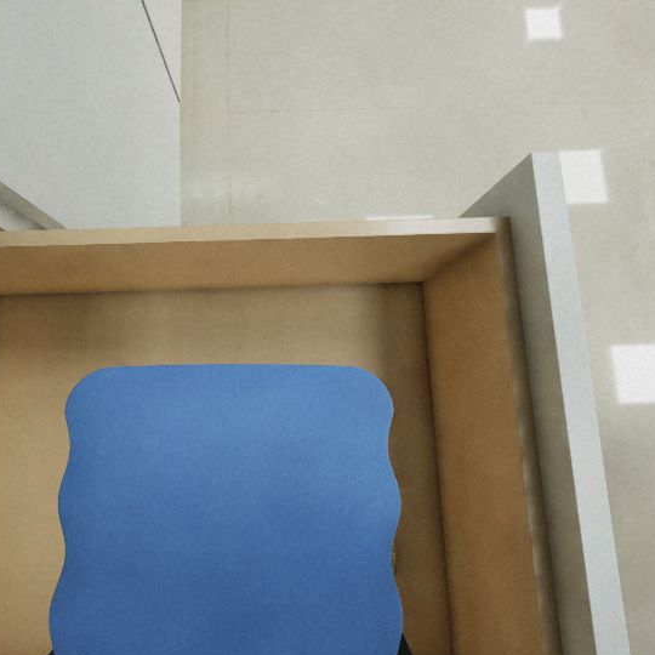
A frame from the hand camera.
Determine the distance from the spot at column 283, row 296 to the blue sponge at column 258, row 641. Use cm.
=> 37.9 cm
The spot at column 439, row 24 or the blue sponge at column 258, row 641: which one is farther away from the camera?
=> the spot at column 439, row 24
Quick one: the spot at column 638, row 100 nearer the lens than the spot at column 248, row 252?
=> no
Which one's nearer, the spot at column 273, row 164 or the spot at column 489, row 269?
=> the spot at column 489, row 269
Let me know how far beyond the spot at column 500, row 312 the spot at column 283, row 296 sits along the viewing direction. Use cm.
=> 12.5 cm
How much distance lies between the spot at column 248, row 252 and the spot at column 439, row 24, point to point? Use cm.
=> 107.6 cm
